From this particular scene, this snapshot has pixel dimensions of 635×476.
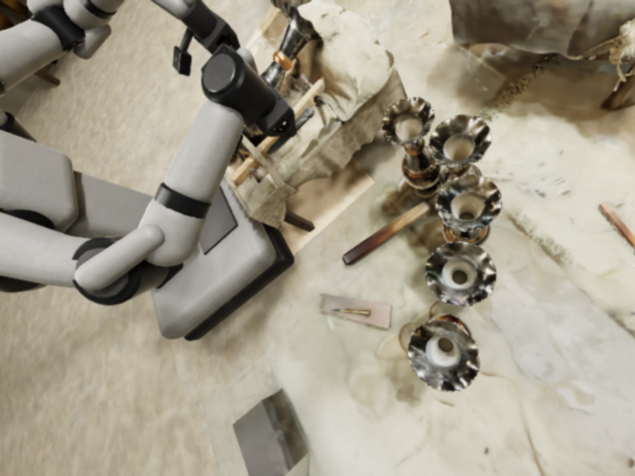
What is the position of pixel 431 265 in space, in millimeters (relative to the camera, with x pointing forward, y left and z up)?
(413, -189, -45)

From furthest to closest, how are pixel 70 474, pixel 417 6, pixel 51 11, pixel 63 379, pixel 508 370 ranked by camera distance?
pixel 63 379 > pixel 70 474 > pixel 417 6 > pixel 51 11 > pixel 508 370

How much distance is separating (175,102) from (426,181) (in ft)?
4.80

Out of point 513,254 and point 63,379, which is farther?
point 63,379

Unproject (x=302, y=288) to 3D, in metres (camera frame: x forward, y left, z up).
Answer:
(0.875, 0.041, -0.164)

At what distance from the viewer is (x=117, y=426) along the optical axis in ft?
3.87

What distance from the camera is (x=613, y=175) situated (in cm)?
52.5

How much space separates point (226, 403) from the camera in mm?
927

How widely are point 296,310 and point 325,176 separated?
442mm

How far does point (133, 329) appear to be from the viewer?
126.3cm

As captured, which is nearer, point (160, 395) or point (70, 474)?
point (160, 395)

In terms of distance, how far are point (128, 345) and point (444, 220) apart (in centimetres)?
142.2

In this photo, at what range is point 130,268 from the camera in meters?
0.35

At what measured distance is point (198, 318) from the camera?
0.86 m

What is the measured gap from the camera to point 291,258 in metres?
0.83

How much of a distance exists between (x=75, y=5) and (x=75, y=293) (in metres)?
1.48

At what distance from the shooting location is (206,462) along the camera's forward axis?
3.025 feet
